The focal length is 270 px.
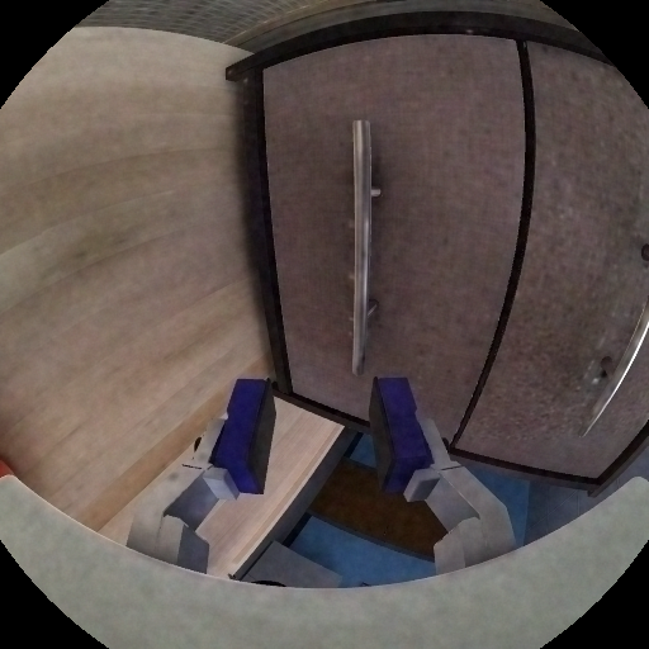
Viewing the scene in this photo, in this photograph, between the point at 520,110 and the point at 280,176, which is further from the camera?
the point at 280,176

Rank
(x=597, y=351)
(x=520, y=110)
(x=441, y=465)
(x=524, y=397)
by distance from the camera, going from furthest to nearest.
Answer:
(x=524, y=397) > (x=597, y=351) > (x=520, y=110) > (x=441, y=465)

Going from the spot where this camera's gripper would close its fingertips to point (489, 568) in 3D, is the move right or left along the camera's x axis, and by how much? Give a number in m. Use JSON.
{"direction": "right", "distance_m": 0.030}

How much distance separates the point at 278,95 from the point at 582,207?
23.9cm

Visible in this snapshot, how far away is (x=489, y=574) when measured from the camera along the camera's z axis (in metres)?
0.025

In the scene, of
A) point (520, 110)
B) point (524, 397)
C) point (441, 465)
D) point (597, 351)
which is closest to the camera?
point (441, 465)

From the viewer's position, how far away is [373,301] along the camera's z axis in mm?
213

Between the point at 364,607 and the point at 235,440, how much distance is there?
0.051 meters

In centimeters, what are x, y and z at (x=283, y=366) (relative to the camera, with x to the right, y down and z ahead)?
(-4.9, 5.0, 31.2)

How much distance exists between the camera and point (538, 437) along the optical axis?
0.600 ft

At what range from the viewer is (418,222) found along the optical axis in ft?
0.546

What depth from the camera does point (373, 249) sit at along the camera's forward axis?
0.634ft

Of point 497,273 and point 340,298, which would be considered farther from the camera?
point 340,298

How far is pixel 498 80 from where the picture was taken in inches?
3.51

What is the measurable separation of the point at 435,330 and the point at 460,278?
0.155 ft

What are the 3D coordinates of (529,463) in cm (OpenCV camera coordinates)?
(21.6, 14.7, 19.8)

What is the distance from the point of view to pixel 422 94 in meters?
0.119

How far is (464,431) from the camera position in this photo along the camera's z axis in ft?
0.741

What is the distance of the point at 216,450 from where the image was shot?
6.4 centimetres

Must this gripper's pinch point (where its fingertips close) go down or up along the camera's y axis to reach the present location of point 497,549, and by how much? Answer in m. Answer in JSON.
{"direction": "down", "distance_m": 0.022}

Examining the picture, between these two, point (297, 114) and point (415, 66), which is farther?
point (297, 114)

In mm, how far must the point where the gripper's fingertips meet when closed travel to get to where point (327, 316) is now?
156

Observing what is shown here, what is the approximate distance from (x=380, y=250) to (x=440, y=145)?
89 millimetres

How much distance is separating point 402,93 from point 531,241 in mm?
129

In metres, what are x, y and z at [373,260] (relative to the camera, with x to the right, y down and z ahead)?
(0.037, -0.049, 0.198)

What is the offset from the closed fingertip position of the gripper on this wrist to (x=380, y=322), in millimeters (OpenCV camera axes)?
(48, -28, 127)

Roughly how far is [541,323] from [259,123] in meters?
0.277
